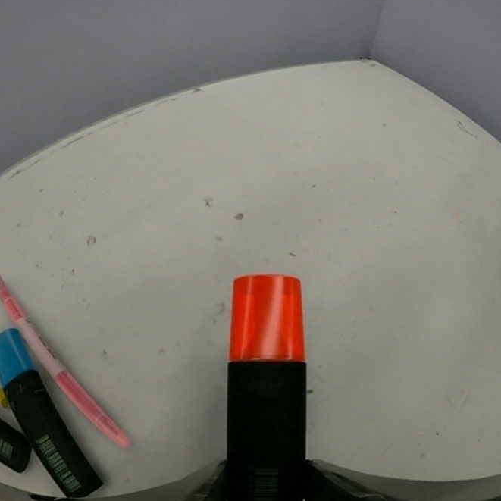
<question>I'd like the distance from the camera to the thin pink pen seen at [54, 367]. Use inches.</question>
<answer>4.9</answer>
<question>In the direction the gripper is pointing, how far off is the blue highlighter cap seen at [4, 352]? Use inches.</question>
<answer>1.5</answer>
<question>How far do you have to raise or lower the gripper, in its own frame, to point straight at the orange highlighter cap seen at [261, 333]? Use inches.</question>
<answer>up by 1.5</answer>
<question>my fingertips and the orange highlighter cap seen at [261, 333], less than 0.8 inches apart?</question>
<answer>no</answer>
